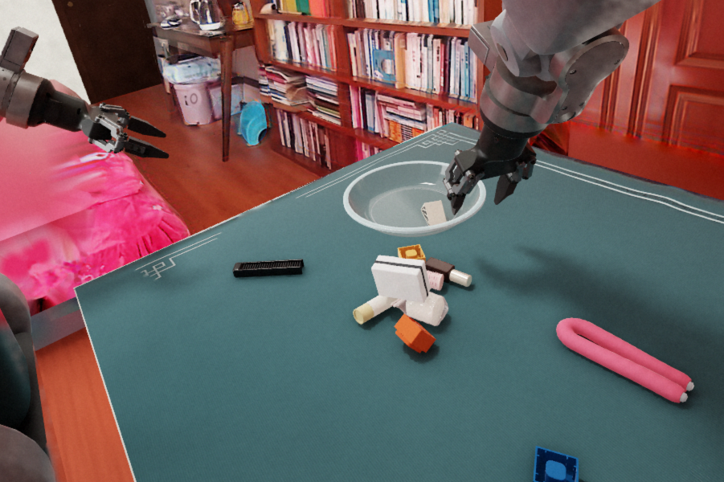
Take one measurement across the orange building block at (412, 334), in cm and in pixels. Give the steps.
Real span ≈ 4.4 cm
Endpoints: (396, 322), (429, 346)
Span in the image = √((429 - 396)² + (346 - 322)²) = 41 px
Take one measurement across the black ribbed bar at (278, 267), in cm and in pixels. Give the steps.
Real span ≈ 10.7 cm
Endpoints: (232, 270), (304, 266)
Span in the image = √((304 - 232)² + (270 - 266)²) = 72 px
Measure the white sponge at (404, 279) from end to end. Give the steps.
Real span ≈ 6.6 cm
Endpoints: (372, 275), (429, 282)
Span in the image = √((429 - 372)² + (282 - 275)²) = 57 px
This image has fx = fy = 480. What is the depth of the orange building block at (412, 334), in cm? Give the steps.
Depth = focal length × real span / span in the image = 480 × 4.4 / 41 = 51.5 cm
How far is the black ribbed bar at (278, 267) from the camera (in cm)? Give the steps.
Depth = focal length × real span / span in the image = 480 × 10.7 / 72 = 71.3 cm
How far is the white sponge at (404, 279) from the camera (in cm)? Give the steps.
Depth = focal length × real span / span in the image = 480 × 6.6 / 57 = 55.6 cm
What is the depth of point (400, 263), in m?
0.570
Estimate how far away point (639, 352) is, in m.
0.483
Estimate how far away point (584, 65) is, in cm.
38.0
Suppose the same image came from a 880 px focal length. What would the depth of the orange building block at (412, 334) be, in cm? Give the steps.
Depth = focal length × real span / span in the image = 880 × 4.4 / 41 = 94.4 cm
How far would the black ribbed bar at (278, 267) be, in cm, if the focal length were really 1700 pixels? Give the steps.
Depth = focal length × real span / span in the image = 1700 × 10.7 / 72 = 252.6 cm
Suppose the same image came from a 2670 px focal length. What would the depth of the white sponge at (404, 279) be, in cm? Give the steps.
Depth = focal length × real span / span in the image = 2670 × 6.6 / 57 = 309.2 cm
